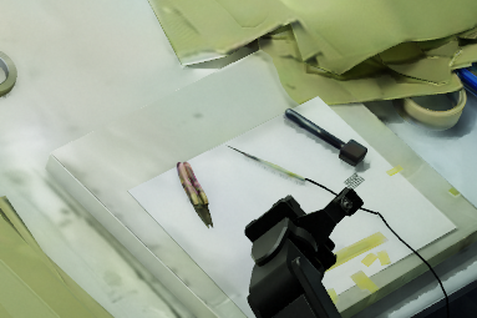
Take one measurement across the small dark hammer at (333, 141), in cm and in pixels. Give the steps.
Physical size ≈ 12.1 cm
Opposite edges: (285, 112), (363, 159)
Size in pixels = √((363 − 285)² + (159 − 112)²) = 91 px
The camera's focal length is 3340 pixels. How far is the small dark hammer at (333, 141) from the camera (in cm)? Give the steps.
Depth = focal length × physical size ÷ size in pixels = 3340 × 12.1 ÷ 91 = 444.1 cm
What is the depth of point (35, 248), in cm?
412.8
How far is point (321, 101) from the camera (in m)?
4.450
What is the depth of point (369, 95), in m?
4.488
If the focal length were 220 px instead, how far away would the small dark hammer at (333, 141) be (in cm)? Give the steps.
Depth = focal length × physical size ÷ size in pixels = 220 × 12.1 ÷ 91 = 29.3 cm
